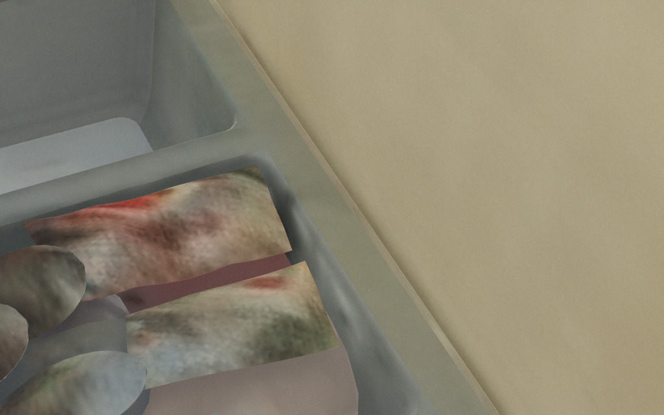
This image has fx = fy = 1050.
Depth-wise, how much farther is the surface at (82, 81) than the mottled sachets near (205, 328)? Approx. 151 mm.
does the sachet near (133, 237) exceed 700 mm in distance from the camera No.
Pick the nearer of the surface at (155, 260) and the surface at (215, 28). The surface at (155, 260).
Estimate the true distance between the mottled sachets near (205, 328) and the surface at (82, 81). Approx. 195 mm.
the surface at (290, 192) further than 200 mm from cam Yes.
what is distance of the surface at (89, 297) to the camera Approx. 336 mm.
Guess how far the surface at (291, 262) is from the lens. Approx. 405 mm.
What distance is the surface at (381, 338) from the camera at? Approx. 356 mm.
